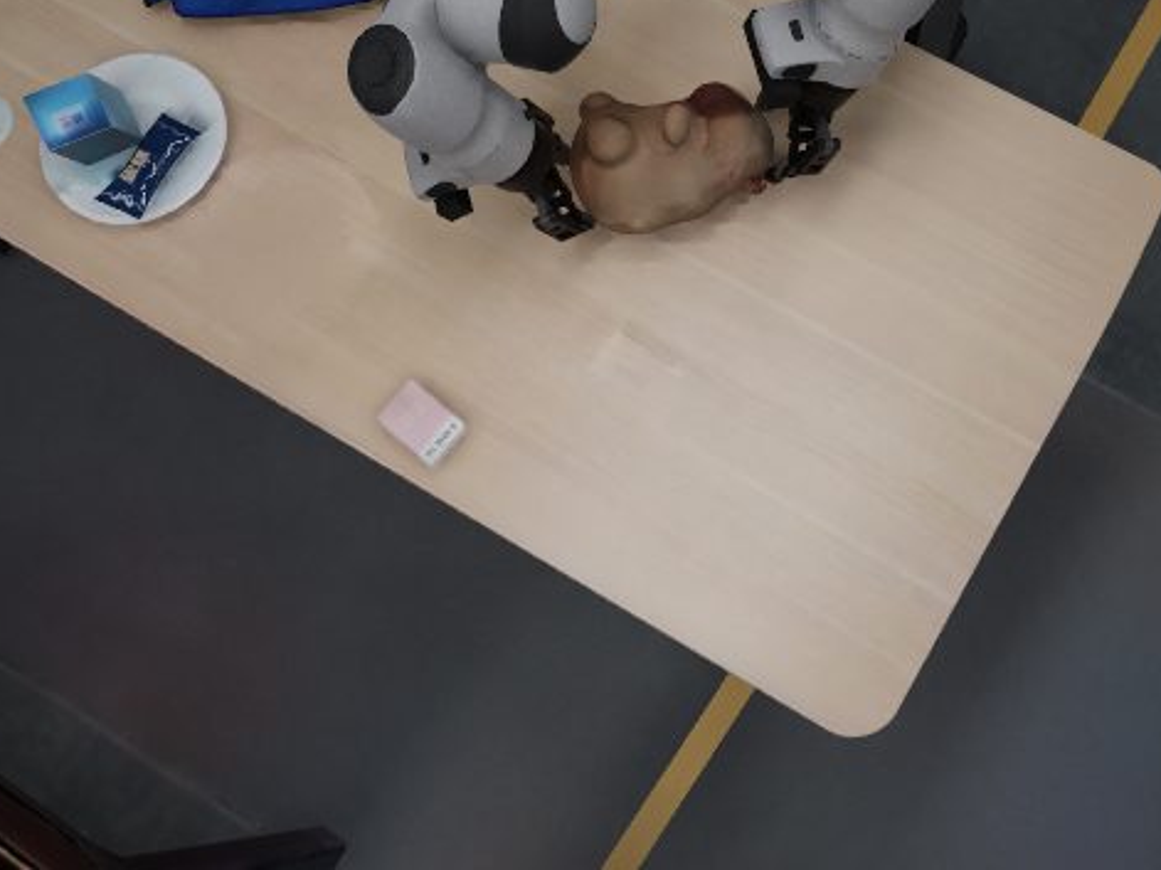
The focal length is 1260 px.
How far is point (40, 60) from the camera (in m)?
1.433
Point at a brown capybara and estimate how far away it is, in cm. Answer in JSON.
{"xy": [656, 149], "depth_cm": 125.8}
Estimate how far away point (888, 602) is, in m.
1.247
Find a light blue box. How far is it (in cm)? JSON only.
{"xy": [80, 134], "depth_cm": 132.0}
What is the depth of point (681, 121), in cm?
124.6
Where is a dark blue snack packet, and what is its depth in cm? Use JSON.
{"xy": [122, 195], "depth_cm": 136.6}
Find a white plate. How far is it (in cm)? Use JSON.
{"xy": [173, 92], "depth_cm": 140.8}
